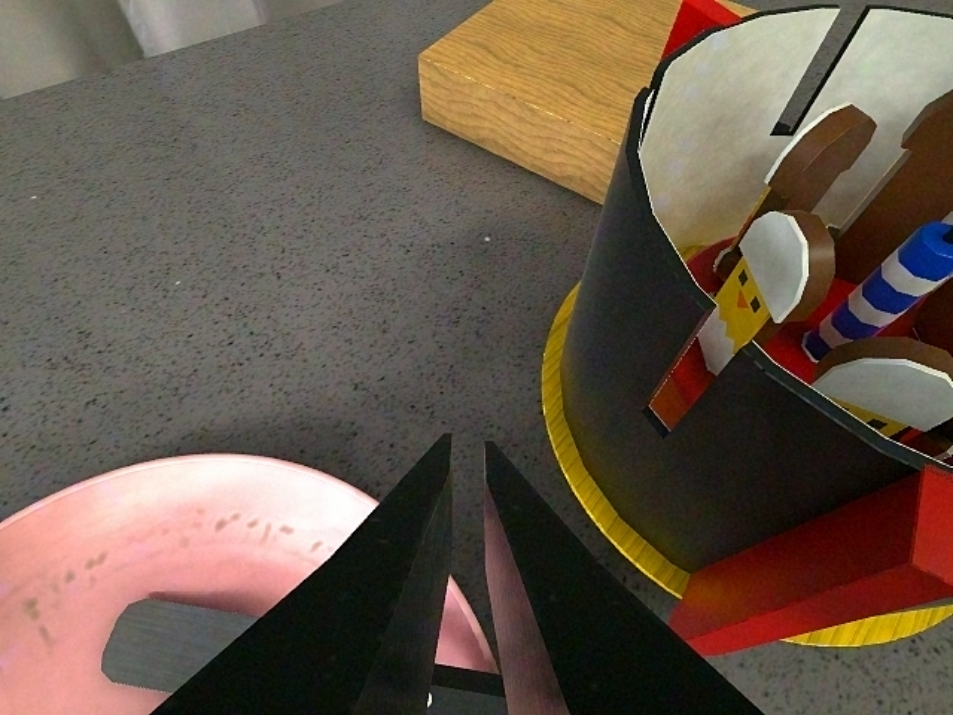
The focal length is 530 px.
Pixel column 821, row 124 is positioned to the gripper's right.
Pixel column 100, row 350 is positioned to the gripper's left.
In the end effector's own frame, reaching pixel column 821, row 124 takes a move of 0.09 m to the right, 0.06 m up and 0.07 m forward.
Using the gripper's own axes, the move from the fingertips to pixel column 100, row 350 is 0.19 m to the left, 0.05 m down and 0.16 m forward.
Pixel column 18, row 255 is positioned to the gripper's left.
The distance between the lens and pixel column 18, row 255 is 0.30 m.
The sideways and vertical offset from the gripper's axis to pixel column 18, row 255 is 0.26 m to the left and 0.02 m down.
